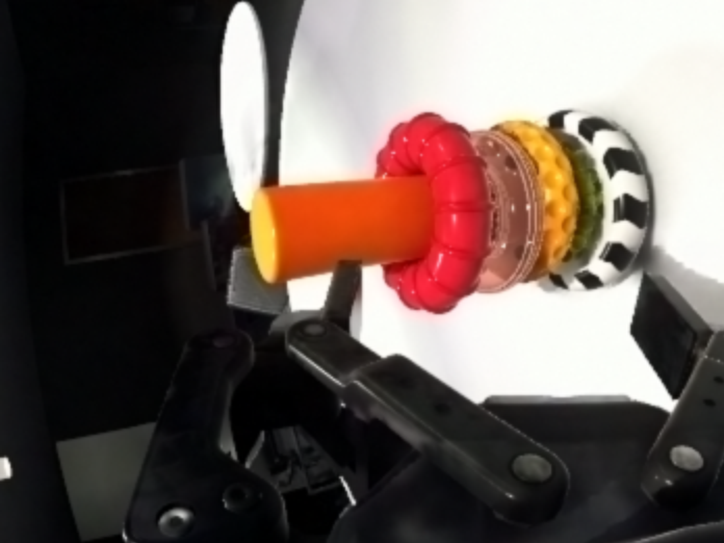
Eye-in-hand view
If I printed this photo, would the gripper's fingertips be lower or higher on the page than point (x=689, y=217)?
Lower.
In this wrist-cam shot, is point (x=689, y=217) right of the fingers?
Yes.
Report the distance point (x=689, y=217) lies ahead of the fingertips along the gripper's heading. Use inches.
Roughly 3.3 inches.
